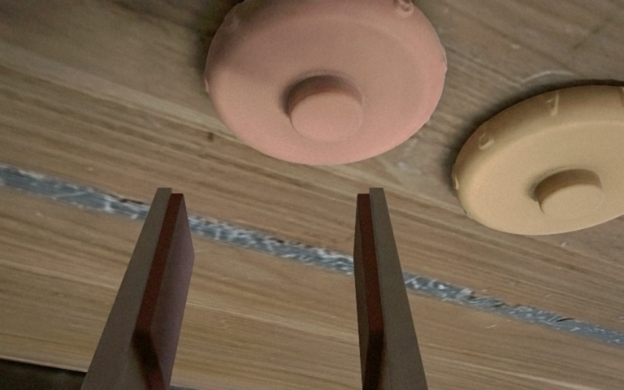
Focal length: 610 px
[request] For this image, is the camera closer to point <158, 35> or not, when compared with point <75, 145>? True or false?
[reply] True.
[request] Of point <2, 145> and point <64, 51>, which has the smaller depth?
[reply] Point <64, 51>.
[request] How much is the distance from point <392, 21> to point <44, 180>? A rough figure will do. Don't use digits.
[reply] Eighteen centimetres.
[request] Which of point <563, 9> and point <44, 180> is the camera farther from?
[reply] Point <44, 180>.
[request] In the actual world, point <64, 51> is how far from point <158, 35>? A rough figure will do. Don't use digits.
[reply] Four centimetres.
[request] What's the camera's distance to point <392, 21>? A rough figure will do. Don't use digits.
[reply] Nineteen centimetres.
